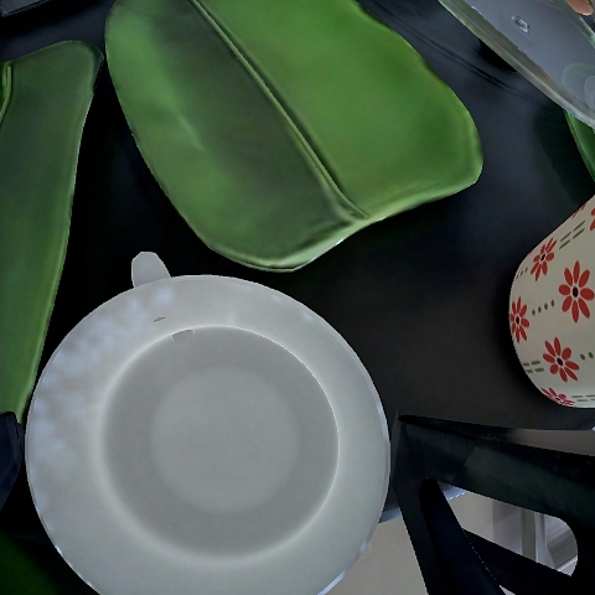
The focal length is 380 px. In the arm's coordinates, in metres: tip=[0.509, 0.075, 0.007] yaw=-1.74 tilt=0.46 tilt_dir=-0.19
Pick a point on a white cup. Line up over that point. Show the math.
White cup: pixel (172, 414)
Spot straight below the gripper: (211, 437)
Gap right in the picture ~ -0.012 m
Gap up in the picture ~ 0.007 m
Picture right, in the arm's axes = (cos(yaw), sin(yaw)) = (cos(-1.74), sin(-1.74)) = (-0.168, -0.986)
Picture up, in the arm's axes = (-sin(yaw), cos(yaw)) = (0.986, -0.168)
Move = gap right * picture right + gap up * picture up = -0.012 * (-0.168, -0.986) + 0.007 * (0.986, -0.168) = (0.009, 0.011) m
Target = tip + move = (0.509, 0.075) + (0.009, 0.011) = (0.518, 0.086) m
Length of the move = sqrt(0.009**2 + 0.011**2) = 0.014 m
Already lined up (within 0.02 m)? 0.014 < 0.02, so yes
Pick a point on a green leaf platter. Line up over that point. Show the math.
Green leaf platter: pixel (218, 122)
Spot straight below the gripper: (211, 437)
Gap right in the picture ~ -0.002 m
Gap up in the picture ~ 0.130 m
Picture right, in the arm's axes = (cos(yaw), sin(yaw)) = (cos(-1.74), sin(-1.74)) = (-0.168, -0.986)
Picture up, in the arm's axes = (-sin(yaw), cos(yaw)) = (0.986, -0.168)
Move = gap right * picture right + gap up * picture up = -0.002 * (-0.168, -0.986) + 0.130 * (0.986, -0.168) = (0.129, -0.020) m
Target = tip + move = (0.509, 0.075) + (0.129, -0.020) = (0.638, 0.055) m
Length of the move = sqrt(0.129**2 + (-0.020)**2) = 0.131 m
Already lined up (within 0.02 m)? 0.131 >= 0.02, so no
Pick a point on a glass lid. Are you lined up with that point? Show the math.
Glass lid: pixel (528, 29)
Spot straight below the gripper: (211, 437)
Gap right in the picture ~ 0.188 m
Gap up in the picture ~ 0.221 m
Picture right, in the arm's axes = (cos(yaw), sin(yaw)) = (cos(-1.74), sin(-1.74)) = (-0.168, -0.986)
Picture up, in the arm's axes = (-sin(yaw), cos(yaw)) = (0.986, -0.168)
Move = gap right * picture right + gap up * picture up = 0.188 * (-0.168, -0.986) + 0.221 * (0.986, -0.168) = (0.186, -0.222) m
Target = tip + move = (0.509, 0.075) + (0.186, -0.222) = (0.695, -0.147) m
Length of the move = sqrt(0.186**2 + (-0.222)**2) = 0.290 m
Lined up (within 0.02 m)? 0.290 >= 0.02, so no
